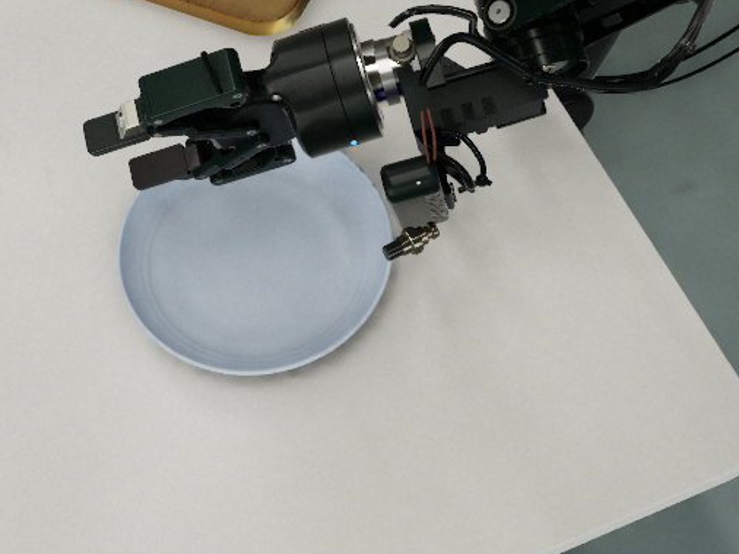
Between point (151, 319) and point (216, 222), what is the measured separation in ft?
0.305

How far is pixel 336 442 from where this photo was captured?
795mm

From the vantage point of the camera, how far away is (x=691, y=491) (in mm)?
788

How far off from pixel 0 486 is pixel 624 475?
411 millimetres

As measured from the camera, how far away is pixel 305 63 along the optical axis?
66.7cm

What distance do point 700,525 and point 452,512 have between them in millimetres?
846

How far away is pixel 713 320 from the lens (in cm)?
165.0

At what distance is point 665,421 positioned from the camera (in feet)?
2.630

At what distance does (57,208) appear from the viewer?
87.7 cm

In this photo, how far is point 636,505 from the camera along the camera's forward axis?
0.777 meters

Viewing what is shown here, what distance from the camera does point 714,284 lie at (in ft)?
5.492

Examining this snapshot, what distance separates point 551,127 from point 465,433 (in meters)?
0.254

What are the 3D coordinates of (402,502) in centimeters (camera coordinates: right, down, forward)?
(2.0, 14.5, 77.8)

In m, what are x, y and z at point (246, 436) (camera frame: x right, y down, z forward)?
(-0.084, 0.107, 0.797)

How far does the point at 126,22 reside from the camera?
3.138 ft

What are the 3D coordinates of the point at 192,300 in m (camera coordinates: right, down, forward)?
(-0.127, 0.017, 0.836)
